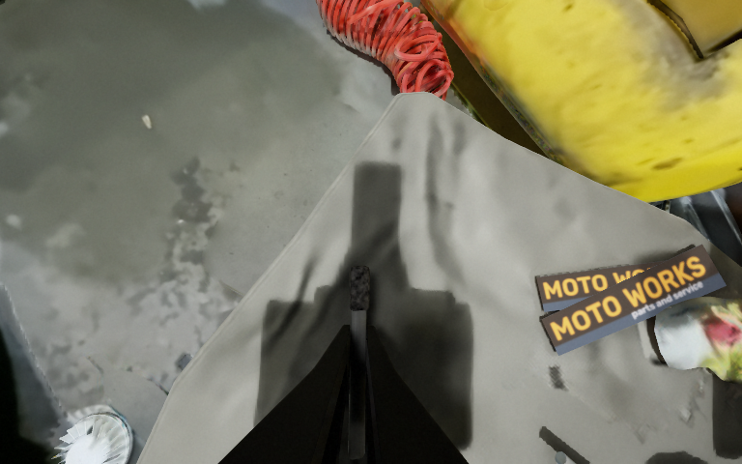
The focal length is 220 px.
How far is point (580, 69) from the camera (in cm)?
27.1
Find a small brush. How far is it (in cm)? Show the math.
Location: (356, 435)
Endpoints: (358, 458), (359, 265)
Size in pixels = √((359 - 358)² + (458 - 265)²) = 193 px
Physical size ≈ 7.9 cm
Depth = focal length · physical size / size in pixels = 220 · 7.9 / 193 = 9.0 cm
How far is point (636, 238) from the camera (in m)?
0.128
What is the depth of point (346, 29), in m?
0.466
